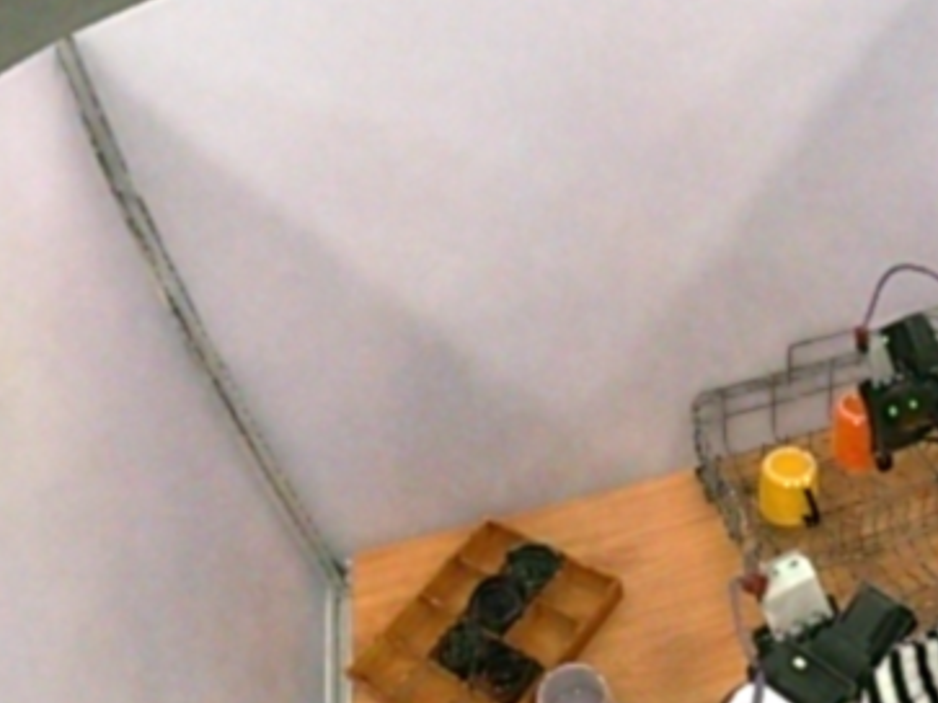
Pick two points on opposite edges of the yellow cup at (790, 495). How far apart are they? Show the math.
True span ≈ 11.4 cm
Edges: (790, 447), (790, 524)
Apparent span = 524 − 447 = 77 px
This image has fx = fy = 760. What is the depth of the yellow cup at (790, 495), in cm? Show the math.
Distance = focal length × true span / apparent span = 760 × 11.4 / 77 = 112.5 cm
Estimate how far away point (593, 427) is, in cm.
119.6
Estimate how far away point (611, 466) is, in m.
1.255
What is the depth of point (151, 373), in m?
0.841
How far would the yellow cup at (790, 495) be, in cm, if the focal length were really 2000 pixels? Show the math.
Distance = focal length × true span / apparent span = 2000 × 11.4 / 77 = 296.1 cm
